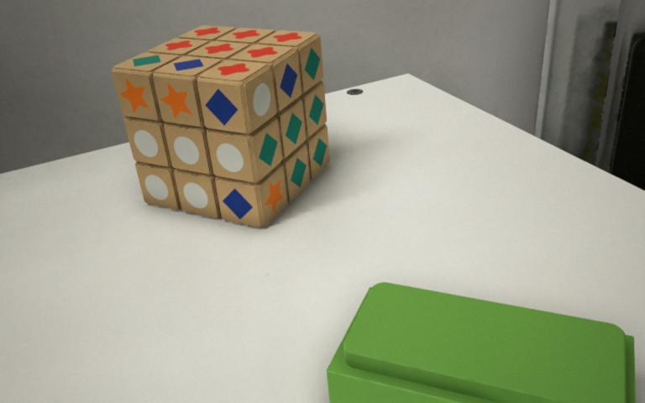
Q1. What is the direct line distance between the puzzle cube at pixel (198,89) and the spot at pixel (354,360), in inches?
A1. roughly 4.4 inches

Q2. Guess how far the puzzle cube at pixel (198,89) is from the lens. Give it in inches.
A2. Close to 8.2 inches.

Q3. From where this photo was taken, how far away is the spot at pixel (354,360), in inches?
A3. Somewhere near 5.5 inches.

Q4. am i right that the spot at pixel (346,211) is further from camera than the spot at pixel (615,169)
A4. no

